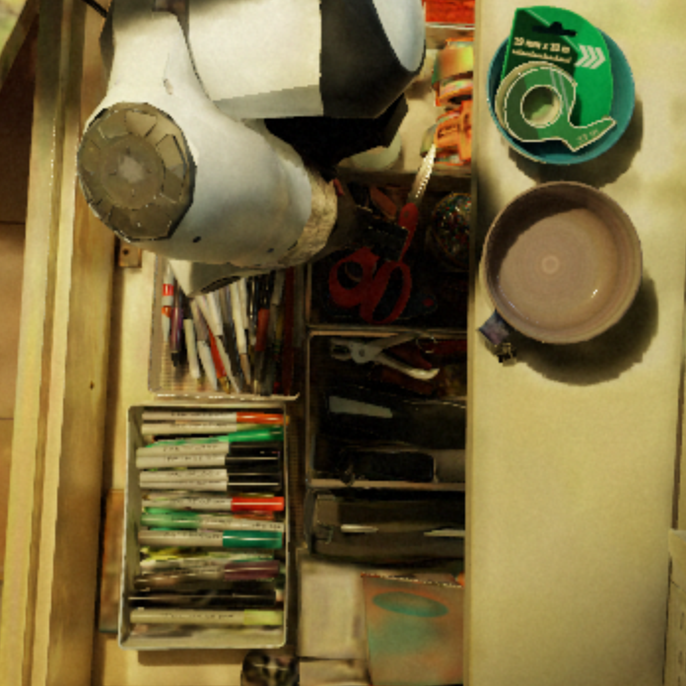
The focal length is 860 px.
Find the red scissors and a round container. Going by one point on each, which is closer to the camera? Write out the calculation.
Red scissors: at (361, 292), depth ≈ 84.5 cm
Round container: at (545, 276), depth ≈ 65.4 cm
Compare the depths: 65.4 < 84.5
Closer to the camera: round container
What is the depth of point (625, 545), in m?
0.68
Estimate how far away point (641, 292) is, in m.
0.70
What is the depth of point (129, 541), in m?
0.80
